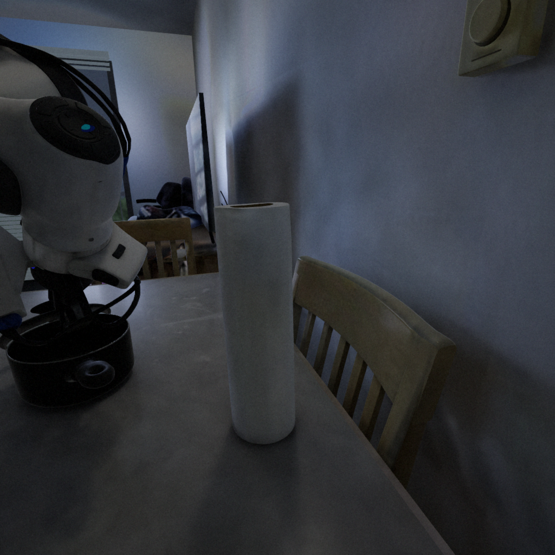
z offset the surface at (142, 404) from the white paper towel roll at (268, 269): 0.139 meters.
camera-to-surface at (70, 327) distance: 0.393 meters.
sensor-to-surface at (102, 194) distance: 0.313 meters.
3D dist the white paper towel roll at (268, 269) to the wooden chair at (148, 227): 1.222 meters.
